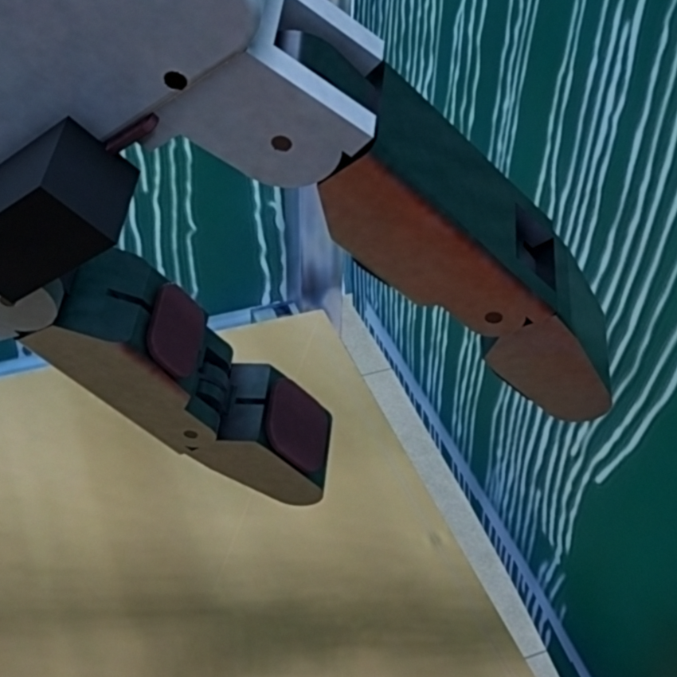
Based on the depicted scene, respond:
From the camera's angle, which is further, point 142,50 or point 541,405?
point 541,405

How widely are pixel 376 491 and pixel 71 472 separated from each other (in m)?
0.177

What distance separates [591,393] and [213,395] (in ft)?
0.412

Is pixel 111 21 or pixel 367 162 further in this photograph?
pixel 367 162

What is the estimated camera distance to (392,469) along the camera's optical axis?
1.922 ft

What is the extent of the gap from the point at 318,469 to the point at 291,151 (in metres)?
0.159

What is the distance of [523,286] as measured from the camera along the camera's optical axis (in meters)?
0.262

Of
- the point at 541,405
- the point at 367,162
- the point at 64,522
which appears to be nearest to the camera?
the point at 367,162

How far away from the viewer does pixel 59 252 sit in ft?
0.754

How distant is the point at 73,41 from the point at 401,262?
0.320ft

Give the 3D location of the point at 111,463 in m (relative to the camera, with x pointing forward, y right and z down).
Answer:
(0.586, -0.133, 0.073)

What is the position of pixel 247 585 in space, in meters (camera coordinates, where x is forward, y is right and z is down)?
(0.522, -0.047, 0.128)

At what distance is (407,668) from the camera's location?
1.594ft

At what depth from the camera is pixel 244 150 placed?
0.232 m

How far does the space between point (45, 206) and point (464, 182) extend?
0.105 meters

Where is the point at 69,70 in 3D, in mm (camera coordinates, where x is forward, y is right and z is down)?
(216, -59, -59)

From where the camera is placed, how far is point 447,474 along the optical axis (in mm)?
1597

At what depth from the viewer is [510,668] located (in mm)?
487

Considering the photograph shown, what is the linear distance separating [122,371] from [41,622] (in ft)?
0.806

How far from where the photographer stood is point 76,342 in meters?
0.302

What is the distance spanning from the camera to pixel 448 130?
10.24 inches

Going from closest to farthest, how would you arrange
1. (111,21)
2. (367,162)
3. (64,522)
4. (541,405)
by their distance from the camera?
(111,21), (367,162), (541,405), (64,522)

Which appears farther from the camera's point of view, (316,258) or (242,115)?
(316,258)
